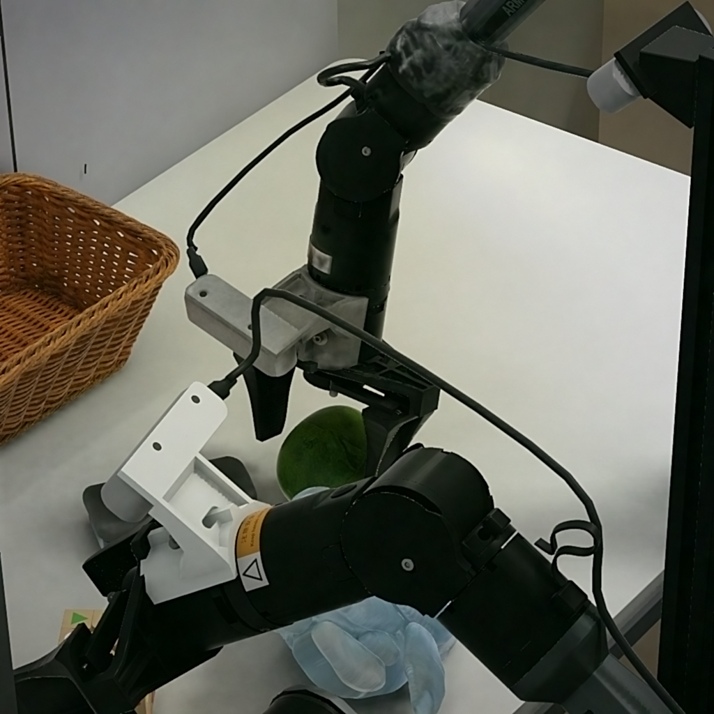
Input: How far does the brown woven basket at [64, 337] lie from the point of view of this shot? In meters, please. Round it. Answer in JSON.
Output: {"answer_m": 2.0}
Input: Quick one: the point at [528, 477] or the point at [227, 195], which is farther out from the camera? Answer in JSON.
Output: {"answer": "point at [227, 195]"}
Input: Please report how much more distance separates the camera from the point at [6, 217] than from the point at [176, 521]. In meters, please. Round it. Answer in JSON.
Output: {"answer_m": 0.8}
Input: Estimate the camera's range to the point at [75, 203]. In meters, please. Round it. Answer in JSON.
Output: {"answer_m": 2.1}
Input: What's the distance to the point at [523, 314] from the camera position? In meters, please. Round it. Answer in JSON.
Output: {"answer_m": 2.2}
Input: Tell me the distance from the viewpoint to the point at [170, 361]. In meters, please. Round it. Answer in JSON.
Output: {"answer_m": 2.1}
